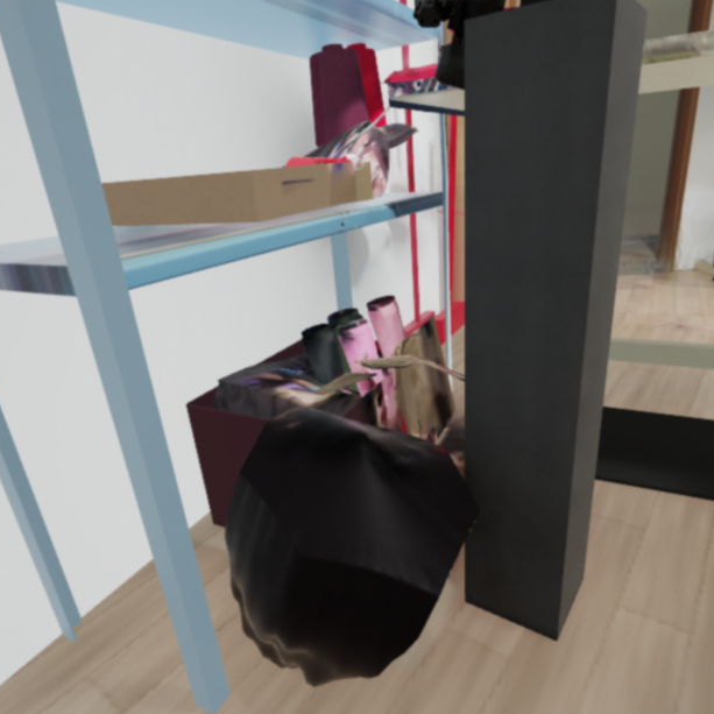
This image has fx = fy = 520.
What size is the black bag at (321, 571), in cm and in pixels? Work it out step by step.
Physical size ≈ 33.6 cm
Endpoints: (277, 665), (390, 428)
Size in the image = √((390 − 277)² + (665 − 428)²) = 263 px
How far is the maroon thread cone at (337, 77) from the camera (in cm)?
93.5
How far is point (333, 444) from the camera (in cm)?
65.3
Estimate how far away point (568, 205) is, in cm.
52.2
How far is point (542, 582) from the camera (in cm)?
71.1
